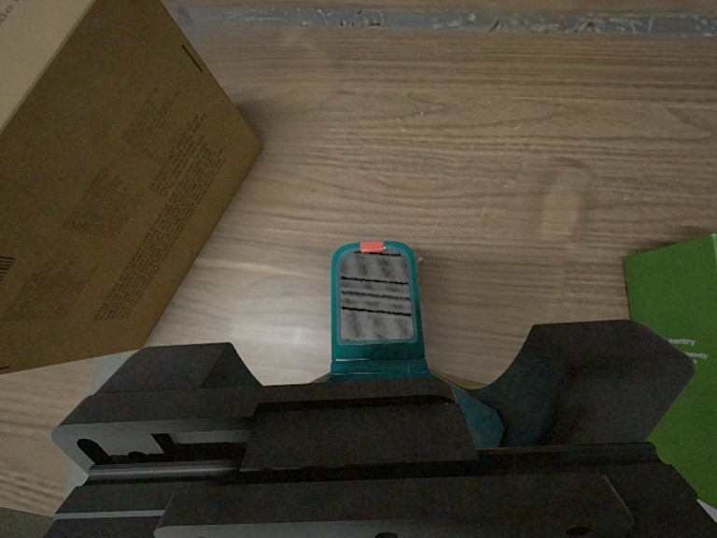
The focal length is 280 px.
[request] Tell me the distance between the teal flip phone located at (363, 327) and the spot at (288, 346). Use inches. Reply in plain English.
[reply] Looks like 4 inches.
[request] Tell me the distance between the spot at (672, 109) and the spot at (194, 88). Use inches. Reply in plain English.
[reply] Looks like 14 inches.
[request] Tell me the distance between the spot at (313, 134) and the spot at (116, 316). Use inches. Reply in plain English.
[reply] Looks like 8 inches.
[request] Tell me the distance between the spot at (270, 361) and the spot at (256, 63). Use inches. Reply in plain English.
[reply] Looks like 11 inches.
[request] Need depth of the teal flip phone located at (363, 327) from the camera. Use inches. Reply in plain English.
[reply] Maybe 6 inches.
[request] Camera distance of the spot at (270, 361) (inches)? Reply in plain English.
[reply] Roughly 9 inches from the viewpoint.
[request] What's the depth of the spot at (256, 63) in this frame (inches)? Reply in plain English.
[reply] Depth: 10 inches.
